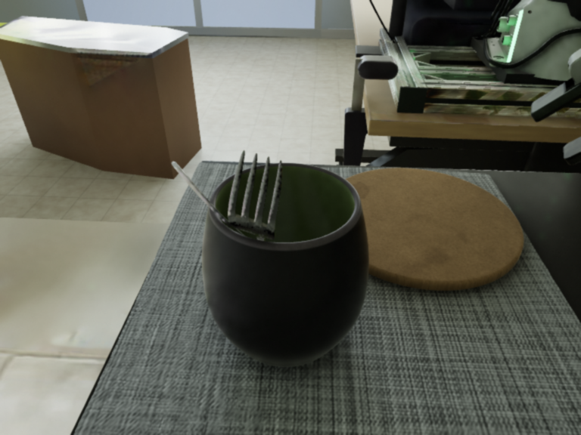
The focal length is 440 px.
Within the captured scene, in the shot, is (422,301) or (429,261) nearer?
(422,301)

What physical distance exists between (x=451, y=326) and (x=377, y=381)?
0.076m

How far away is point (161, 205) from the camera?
1.772 meters

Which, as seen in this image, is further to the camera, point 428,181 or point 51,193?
point 51,193

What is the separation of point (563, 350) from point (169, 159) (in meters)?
1.761

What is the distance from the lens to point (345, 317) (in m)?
0.255

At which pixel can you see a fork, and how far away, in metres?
(242,219), 0.205 metres

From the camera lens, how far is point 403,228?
0.398m

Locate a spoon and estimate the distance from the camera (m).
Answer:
(204, 200), 0.213 m

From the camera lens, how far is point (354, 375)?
28.5cm

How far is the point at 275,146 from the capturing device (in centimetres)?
219.4

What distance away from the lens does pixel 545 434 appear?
25.5 cm

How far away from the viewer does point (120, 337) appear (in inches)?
12.19

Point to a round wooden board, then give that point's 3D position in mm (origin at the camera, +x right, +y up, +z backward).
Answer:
(449, 244), at (137, -23, -379)

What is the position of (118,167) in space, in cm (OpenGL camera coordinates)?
(-76.5, 22.4, -196.4)

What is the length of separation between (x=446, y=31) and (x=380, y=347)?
0.741 meters

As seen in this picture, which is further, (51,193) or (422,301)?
(51,193)

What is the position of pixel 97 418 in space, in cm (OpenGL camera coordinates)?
(-11.4, -11.9, -26.1)

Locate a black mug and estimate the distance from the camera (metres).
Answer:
[295,297], 0.231 metres

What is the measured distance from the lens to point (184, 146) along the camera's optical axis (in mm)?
2000

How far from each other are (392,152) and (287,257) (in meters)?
0.554
